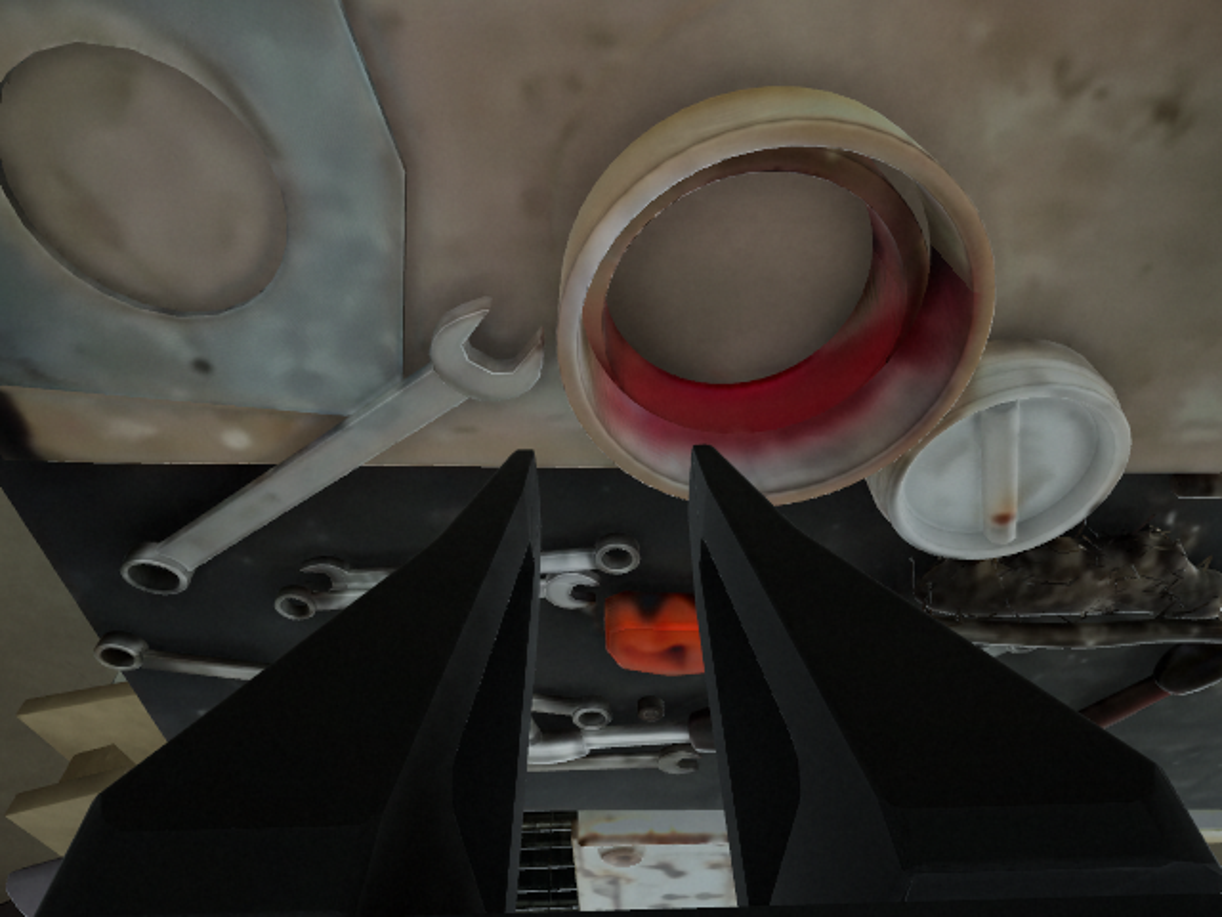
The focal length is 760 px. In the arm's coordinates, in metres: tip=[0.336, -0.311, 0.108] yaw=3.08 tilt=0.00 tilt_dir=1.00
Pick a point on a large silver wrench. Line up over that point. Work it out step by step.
Large silver wrench: pixel (291, 488)
Where the gripper would land: (606, 249)
Offset right in the picture ≈ -0.097 m
Offset up in the picture ≈ -0.070 m
Picture right, in the arm's axes = (cos(yaw), sin(yaw)) = (cos(3.08), sin(3.08)) = (-0.998, 0.062)
Picture up, in the arm's axes = (-sin(yaw), cos(yaw)) = (-0.062, -0.998)
Move = offset right × picture right + offset up × picture up = -0.097 × (-0.998, 0.062) + (-0.070) × (-0.062, -0.998) = (0.101, 0.064) m
Target = tip + move = (0.336, -0.311) + (0.101, 0.064) = (0.437, -0.247) m
Distance to move = √(0.101² + 0.064²) = 0.120 m
Lined up before the move (within 0.02 m)? 0.120 ≥ 0.02, so no
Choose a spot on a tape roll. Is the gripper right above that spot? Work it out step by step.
Tape roll: pixel (925, 375)
Where the gripper would land: (606, 249)
Offset right in the picture ≈ 0.067 m
Offset up in the picture ≈ -0.012 m
Picture right, in the arm's axes = (cos(yaw), sin(yaw)) = (cos(3.08), sin(3.08)) = (-0.998, 0.062)
Picture up, in the arm's axes = (-sin(yaw), cos(yaw)) = (-0.062, -0.998)
Move = offset right × picture right + offset up × picture up = 0.067 × (-0.998, 0.062) + (-0.012) × (-0.062, -0.998) = (-0.066, 0.016) m
Target = tip + move = (0.336, -0.311) + (-0.066, 0.016) = (0.270, -0.295) m
Distance to move = √((-0.066)² + 0.016²) = 0.068 m
Lined up (within 0.02 m)? 0.068 ≥ 0.02, so no
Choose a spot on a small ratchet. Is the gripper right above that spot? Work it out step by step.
Small ratchet: pixel (545, 751)
Where the gripper would land: (606, 249)
Offset right in the picture ≈ -0.033 m
Offset up in the picture ≈ -0.228 m
Picture right, in the arm's axes = (cos(yaw), sin(yaw)) = (cos(3.08), sin(3.08)) = (-0.998, 0.062)
Picture up, in the arm's axes = (-sin(yaw), cos(yaw)) = (-0.062, -0.998)
Move = offset right × picture right + offset up × picture up = -0.033 × (-0.998, 0.062) + (-0.228) × (-0.062, -0.998) = (0.047, 0.225) m
Target = tip + move = (0.336, -0.311) + (0.047, 0.225) = (0.383, -0.086) m
Distance to move = √(0.047² + 0.225²) = 0.230 m
Lined up (within 0.02 m)? 0.230 ≥ 0.02, so no
